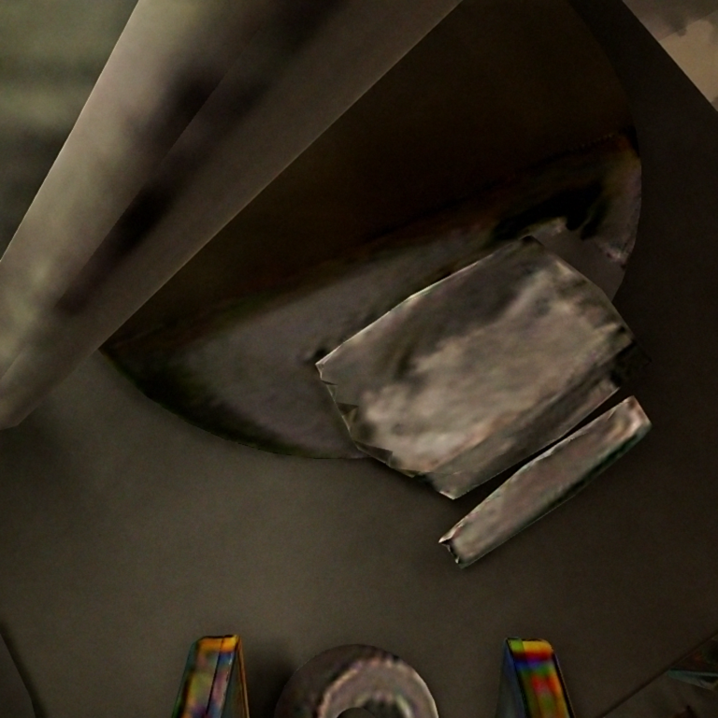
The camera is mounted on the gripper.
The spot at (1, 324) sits 3.2 cm from the camera.
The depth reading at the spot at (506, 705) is 10.2 cm.
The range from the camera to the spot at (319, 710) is 11.7 cm.
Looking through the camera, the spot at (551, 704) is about 9.2 cm away.
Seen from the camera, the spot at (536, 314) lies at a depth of 12.4 cm.
